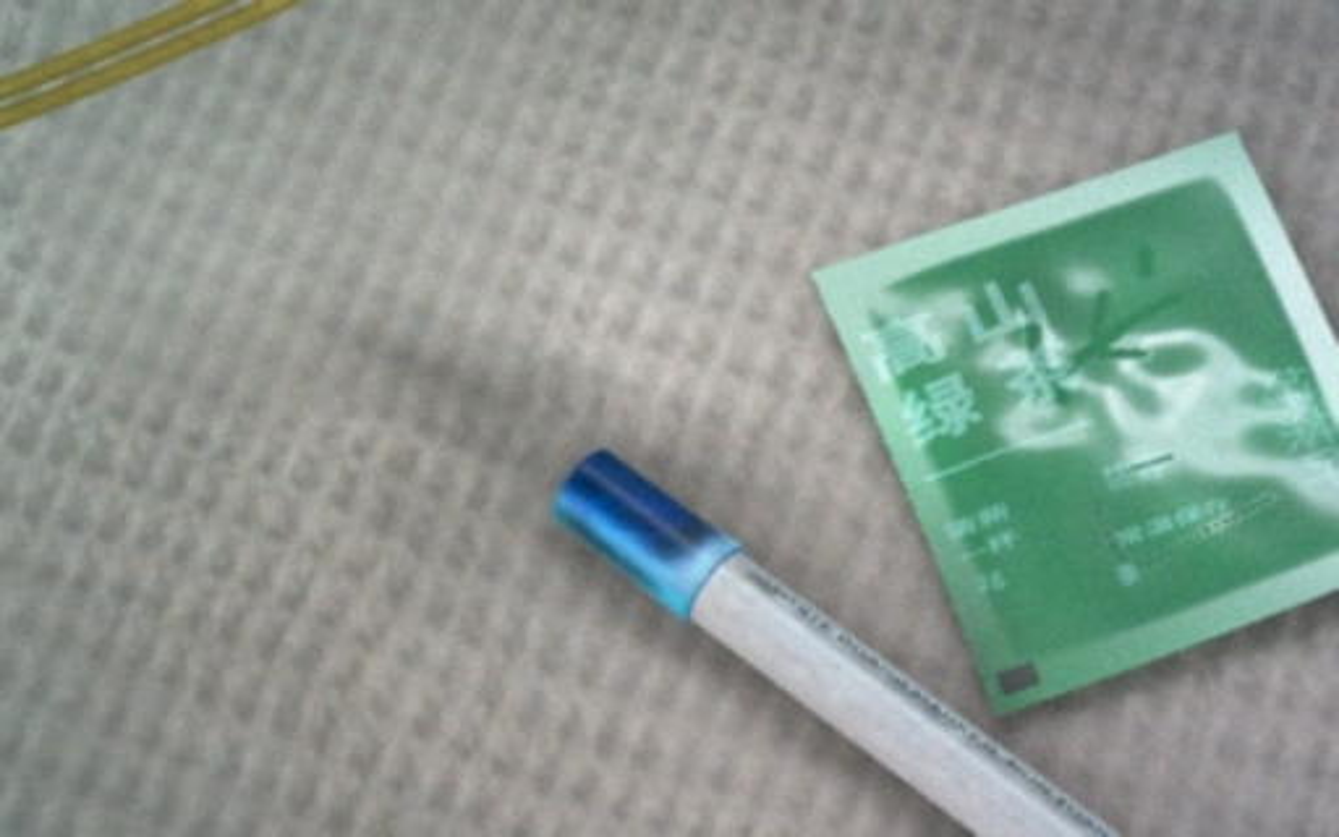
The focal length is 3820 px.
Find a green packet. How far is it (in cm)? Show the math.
Location: (1149, 448)
Edge pixels: (910, 494), (1331, 332)
Size in the image = √((1331 − 910)² + (494 − 332)²) = 451 px
True size ≈ 8.4 cm
Depth = focal length × true size ÷ size in the image = 3820 × 8.4 ÷ 451 = 71.1 cm
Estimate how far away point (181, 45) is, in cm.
58.7
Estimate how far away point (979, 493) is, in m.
0.697
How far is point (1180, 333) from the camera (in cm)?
70.6
